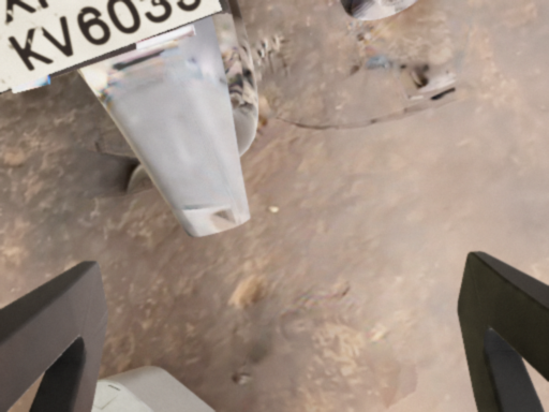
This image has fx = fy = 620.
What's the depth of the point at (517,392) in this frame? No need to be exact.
10 cm
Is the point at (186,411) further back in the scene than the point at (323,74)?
no
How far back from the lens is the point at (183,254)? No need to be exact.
110 cm
